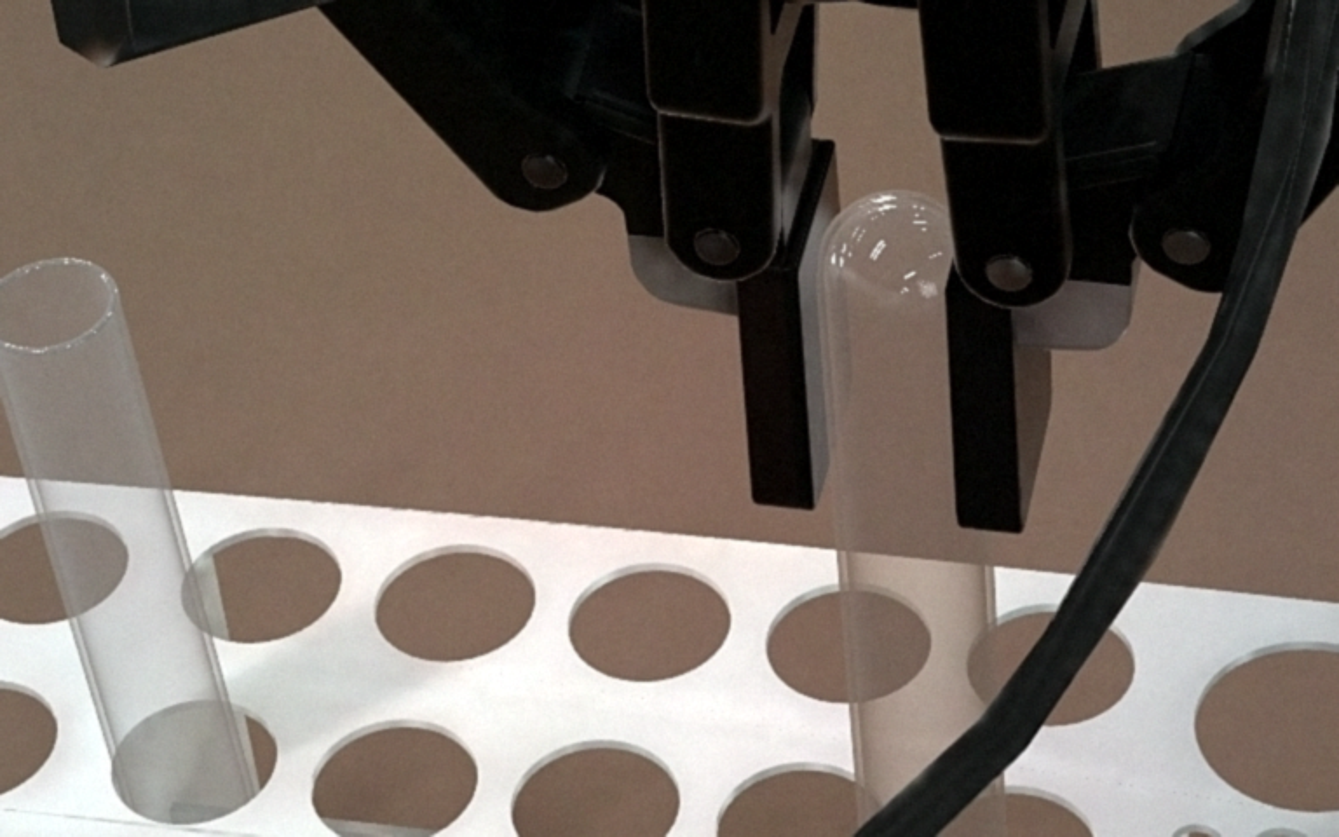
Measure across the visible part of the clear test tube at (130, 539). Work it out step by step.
Real size ≈ 1.8 cm
Endpoints: (50, 561), (181, 526)
Size in pixels = √((181 - 50)² + (561 - 526)²) = 136 px
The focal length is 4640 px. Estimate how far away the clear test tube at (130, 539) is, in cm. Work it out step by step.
Distance = focal length · real size / size in pixels = 4640 · 1.8 / 136 = 61.4 cm
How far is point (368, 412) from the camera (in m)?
0.832
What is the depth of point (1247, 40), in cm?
47.6
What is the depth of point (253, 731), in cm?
77.8
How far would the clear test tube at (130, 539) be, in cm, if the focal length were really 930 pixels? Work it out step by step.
Distance = focal length · real size / size in pixels = 930 · 1.8 / 136 = 12.3 cm
